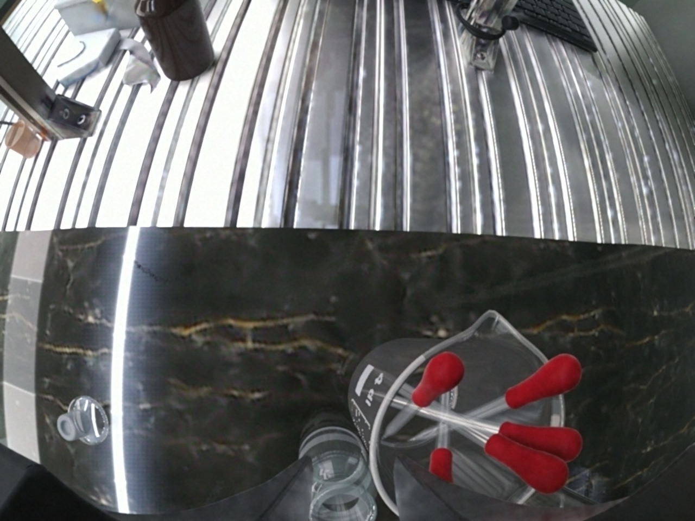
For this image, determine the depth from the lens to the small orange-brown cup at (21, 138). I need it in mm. about 194 mm
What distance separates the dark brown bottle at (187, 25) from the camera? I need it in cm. about 19.5 cm
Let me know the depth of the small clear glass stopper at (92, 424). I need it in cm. about 17.8 cm
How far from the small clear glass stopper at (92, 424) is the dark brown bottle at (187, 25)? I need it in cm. about 30.0 cm
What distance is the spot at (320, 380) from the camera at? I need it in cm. about 21.4 cm
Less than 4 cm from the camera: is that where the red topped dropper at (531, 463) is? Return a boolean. false
